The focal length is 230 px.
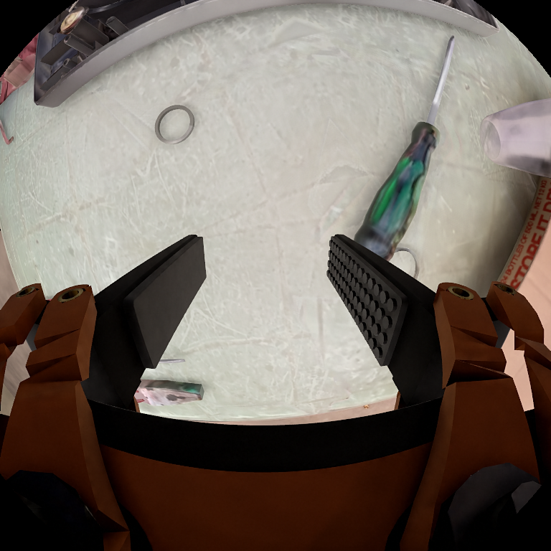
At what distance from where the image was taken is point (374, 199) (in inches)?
5.78

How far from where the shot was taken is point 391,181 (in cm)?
13.7

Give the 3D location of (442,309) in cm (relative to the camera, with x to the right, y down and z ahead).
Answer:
(2.8, 0.6, 3.2)

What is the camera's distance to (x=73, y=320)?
1.00 inches

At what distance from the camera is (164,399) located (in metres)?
0.22

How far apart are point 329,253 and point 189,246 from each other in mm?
60

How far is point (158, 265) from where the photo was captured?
6.3 centimetres

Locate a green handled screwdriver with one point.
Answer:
(392, 224)

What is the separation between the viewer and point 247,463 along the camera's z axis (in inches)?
0.62

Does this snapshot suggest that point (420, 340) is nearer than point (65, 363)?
No

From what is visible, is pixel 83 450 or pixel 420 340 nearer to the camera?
pixel 83 450

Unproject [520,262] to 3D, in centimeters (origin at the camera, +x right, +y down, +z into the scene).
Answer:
(28.8, -1.5, 16.5)

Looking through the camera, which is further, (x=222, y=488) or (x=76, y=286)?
(x=76, y=286)

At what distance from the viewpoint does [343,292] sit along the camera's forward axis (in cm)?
8.7

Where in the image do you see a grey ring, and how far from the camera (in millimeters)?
(185, 108), 125 millimeters

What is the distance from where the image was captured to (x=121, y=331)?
1.66 inches

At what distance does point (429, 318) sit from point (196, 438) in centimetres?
4.3

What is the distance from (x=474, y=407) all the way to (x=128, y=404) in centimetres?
6.0
